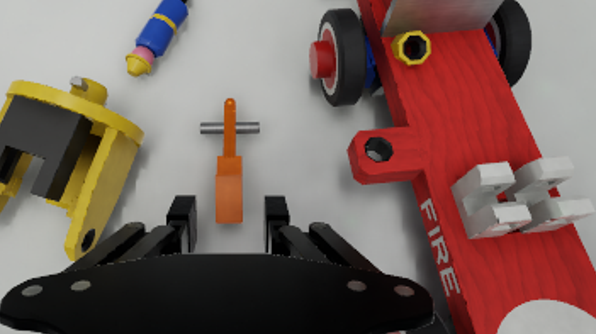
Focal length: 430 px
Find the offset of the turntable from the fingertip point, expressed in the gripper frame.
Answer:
left: 65 mm, up: 32 mm and forward: 9 mm
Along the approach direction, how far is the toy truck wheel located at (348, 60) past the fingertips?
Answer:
approx. 41 mm
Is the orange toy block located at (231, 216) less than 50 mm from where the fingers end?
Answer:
yes
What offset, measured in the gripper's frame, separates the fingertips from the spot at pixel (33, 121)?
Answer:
left: 76 mm, up: 35 mm and forward: 12 mm
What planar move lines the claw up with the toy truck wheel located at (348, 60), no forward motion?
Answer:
right: 52 mm and up: 58 mm
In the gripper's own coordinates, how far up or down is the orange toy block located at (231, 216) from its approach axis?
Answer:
down: 10 mm
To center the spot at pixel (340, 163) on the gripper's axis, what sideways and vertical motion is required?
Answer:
right: 53 mm and up: 7 mm
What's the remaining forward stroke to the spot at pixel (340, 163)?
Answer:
approx. 56 mm
